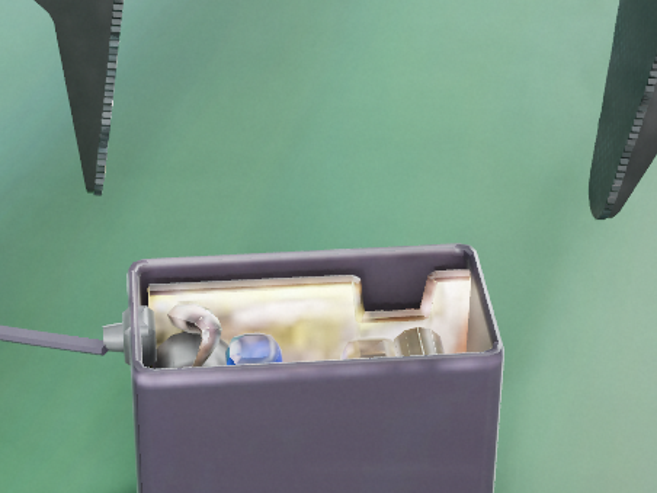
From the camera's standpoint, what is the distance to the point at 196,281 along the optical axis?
297mm

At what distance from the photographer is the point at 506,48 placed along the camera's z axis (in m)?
0.425

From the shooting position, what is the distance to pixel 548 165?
15.37 inches

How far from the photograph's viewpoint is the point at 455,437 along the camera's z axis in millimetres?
286

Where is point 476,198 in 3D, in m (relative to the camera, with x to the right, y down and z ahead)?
(0.027, -0.009, 0.381)

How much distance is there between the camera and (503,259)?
36.6 cm

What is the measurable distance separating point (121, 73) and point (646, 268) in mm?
115

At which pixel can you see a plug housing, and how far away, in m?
(242, 451), 0.283 m

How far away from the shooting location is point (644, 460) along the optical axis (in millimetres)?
324

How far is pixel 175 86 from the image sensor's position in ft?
1.350

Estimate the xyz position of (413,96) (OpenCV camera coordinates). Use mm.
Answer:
(17, -29, 409)

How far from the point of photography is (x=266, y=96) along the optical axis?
40.9 cm
